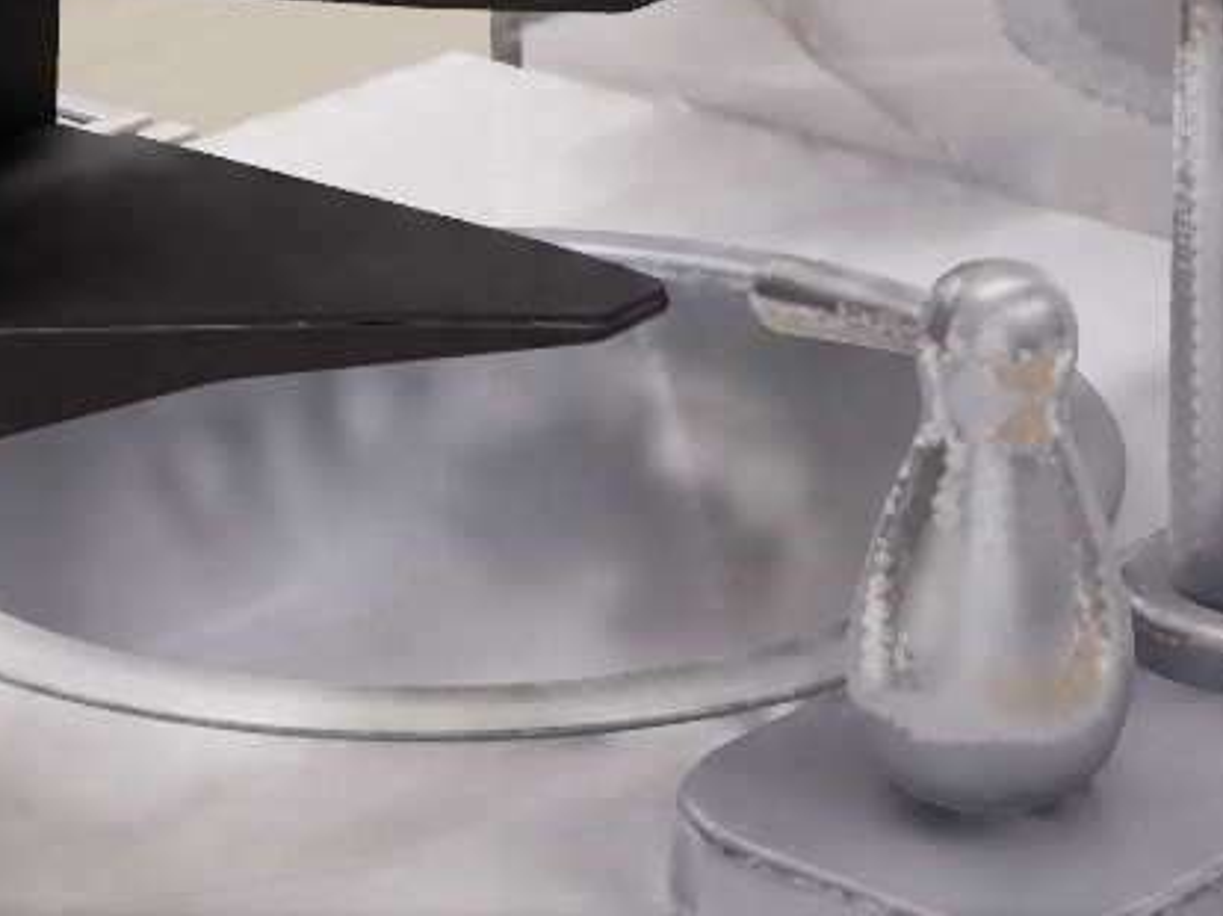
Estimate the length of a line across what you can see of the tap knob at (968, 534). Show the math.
Actual size ≈ 5.1 cm
Endpoints: (910, 298), (1036, 807)
Size in pixels = √((1036 − 910)² + (807 − 298)²) = 524 px
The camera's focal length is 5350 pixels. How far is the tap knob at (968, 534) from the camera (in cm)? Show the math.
Distance from the camera = focal length × actual size ÷ size in pixels = 5350 × 5.1 ÷ 524 = 52.1 cm
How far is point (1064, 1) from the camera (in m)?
0.710
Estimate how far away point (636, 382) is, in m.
0.704
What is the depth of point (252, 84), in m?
1.158
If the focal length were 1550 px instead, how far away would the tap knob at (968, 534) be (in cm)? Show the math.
Distance from the camera = focal length × actual size ÷ size in pixels = 1550 × 5.1 ÷ 524 = 15.1 cm
